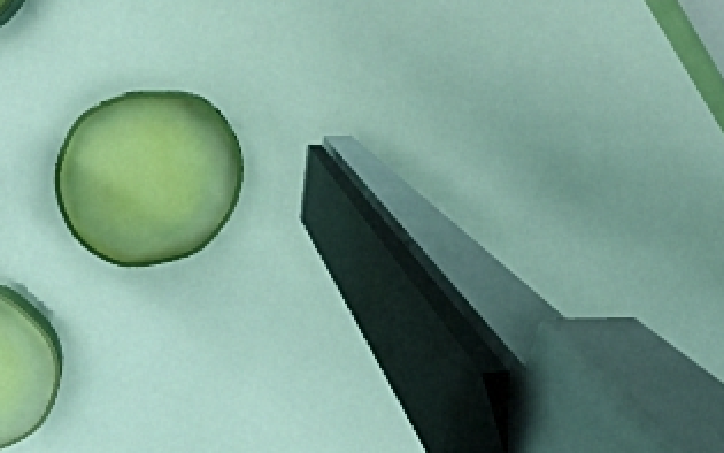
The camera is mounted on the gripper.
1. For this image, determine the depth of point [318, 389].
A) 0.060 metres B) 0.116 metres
B) 0.116 metres
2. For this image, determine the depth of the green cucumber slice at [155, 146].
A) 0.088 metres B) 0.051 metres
A) 0.088 metres
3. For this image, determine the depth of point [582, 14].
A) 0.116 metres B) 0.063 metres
A) 0.116 metres
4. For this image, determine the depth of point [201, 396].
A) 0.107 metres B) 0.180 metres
A) 0.107 metres
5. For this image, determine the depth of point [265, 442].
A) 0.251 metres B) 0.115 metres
B) 0.115 metres
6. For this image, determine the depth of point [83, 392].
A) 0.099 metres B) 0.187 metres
A) 0.099 metres
